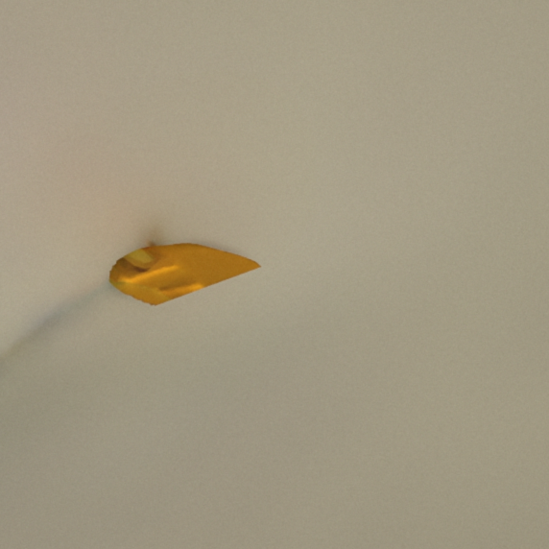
### please estimate depth for the mustard orange cloth at column 197, row 269
Answer in millimeters. Spell it out.
Nine hundred eighty-seven millimetres.

### depth of the spot at column 122, row 276
Answer in millimeters. Spell it out.
Nine hundred forty-seven millimetres.

### Please report the distance between the lens and the spot at column 228, row 278. Answer in millimeters. Spell it out.
One thousand seventeen millimetres.

### Let me check the distance from the spot at column 181, row 281 to the mustard orange cloth at column 197, row 269. Answer in millimeters. Spell it out.
Seventeen millimetres.

### What is the depth value of the spot at column 223, row 262, in millimeters? Spell it out.
Nine hundred ninety-eight millimetres.

### Judging from the image, how far is the spot at column 167, row 287 from the spot at column 122, row 276, in millimeters? Spell it out.
Fifty-one millimetres.

### camera to the spot at column 190, row 247 distance pls
Answer in millimeters. Spell it out.
Nine hundred sixty-seven millimetres.

